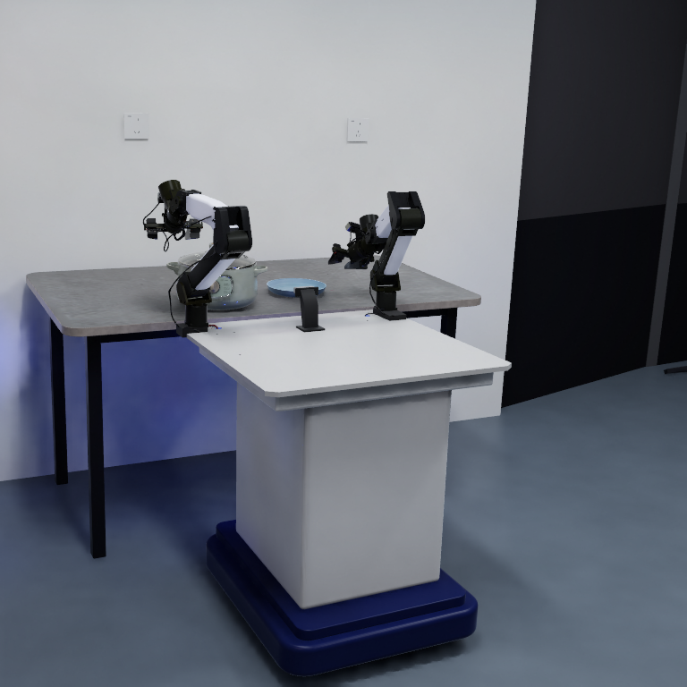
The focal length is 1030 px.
What is the true 3D distance from the point at (553, 179) to the point at (234, 428), in feet? Just the number.
5.9
how far away is the point at (234, 428) from the camera in this shot
Use feet. Just the number.
13.3
What depth would a depth sensor at the camera report for the point at (298, 629), in feet? Just the number.
8.3
